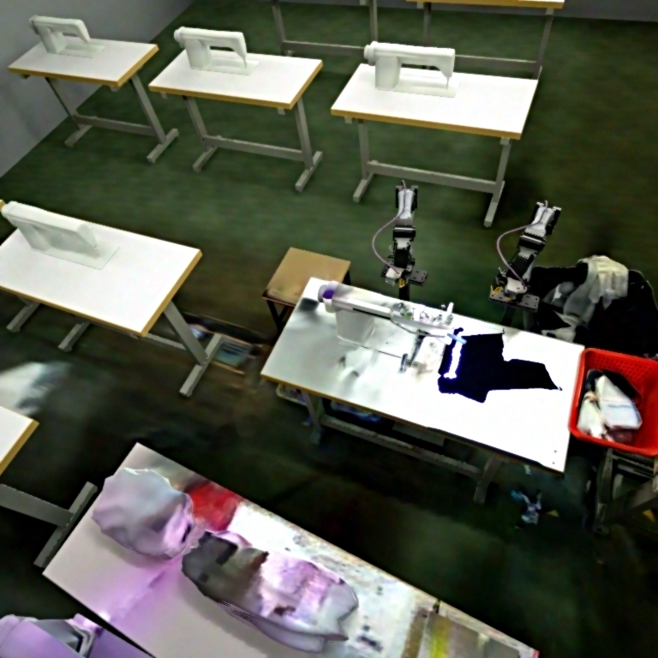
what is distance of the red basket at (648, 432) to the camera
Use a full sentence.
Answer: The red basket at (648, 432) has a depth from the camera of 1.74 metres.
Roughly how far is the point at (499, 231) from the red basket at (648, 432) in the actual scene? Use a full sentence.
Answer: The segment joining the point at (499, 231) and the red basket at (648, 432) has a length of 1.95 metres.
When you look at this picture and think about how far things are from the camera, which would you say is nearer, the white sewing machine at (349, 316) or the point at (358, 631)? Use a full sentence.
Answer: In the depth comparison of the white sewing machine at (349, 316) and the point at (358, 631), the closer one is the point at (358, 631).
What's the camera's distance to the dark navy fabric panel at (474, 374)? Use a full sentence.
Answer: The distance between the lens and the dark navy fabric panel at (474, 374) is 1.94 metres.
Not the pixel distance, the real one: how far is the dark navy fabric panel at (474, 374) from the white sewing machine at (349, 316)? Use a full sentence.
Answer: Taking depth into account, the dark navy fabric panel at (474, 374) and the white sewing machine at (349, 316) are 0.56 metres apart.
